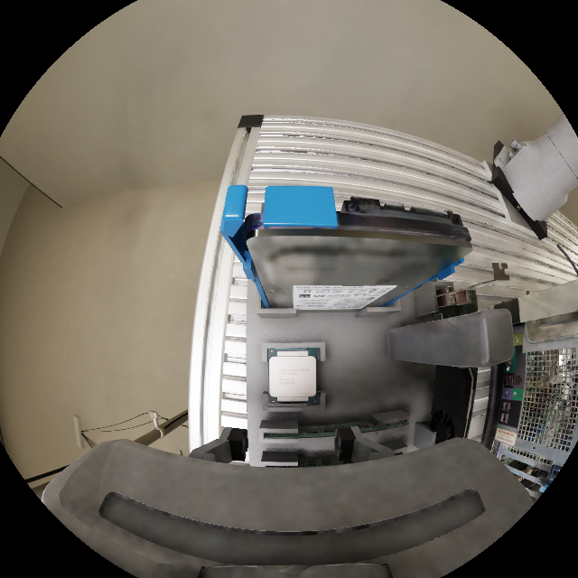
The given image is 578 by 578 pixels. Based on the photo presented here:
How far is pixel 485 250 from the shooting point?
0.25 meters

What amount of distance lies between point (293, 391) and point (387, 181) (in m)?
0.30

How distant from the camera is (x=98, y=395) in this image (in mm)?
951

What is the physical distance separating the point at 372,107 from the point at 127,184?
1.64 metres

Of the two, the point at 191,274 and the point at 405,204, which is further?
the point at 191,274

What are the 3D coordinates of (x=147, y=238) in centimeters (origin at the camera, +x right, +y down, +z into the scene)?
(-88.7, -31.4, 119.5)

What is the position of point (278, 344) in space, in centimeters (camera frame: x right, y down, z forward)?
(-0.9, 5.0, 20.0)

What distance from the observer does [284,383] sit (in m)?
0.19

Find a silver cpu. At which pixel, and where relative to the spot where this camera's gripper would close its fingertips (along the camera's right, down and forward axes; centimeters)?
(289, 372), offset (-0.1, -2.5, 6.4)

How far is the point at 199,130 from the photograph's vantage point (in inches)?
34.82

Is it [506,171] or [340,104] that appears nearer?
[506,171]

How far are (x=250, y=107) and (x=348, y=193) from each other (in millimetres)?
896

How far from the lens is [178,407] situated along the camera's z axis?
37.97 inches

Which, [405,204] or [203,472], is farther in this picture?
[405,204]

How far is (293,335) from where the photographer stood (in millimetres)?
213

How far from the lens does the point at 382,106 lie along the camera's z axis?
69.3 centimetres

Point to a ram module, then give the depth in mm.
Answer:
[330,430], 173 mm

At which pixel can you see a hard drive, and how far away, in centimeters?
(301,227), 7.8 centimeters

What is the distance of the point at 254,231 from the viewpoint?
3.02 inches

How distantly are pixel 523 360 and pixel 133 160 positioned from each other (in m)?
1.77
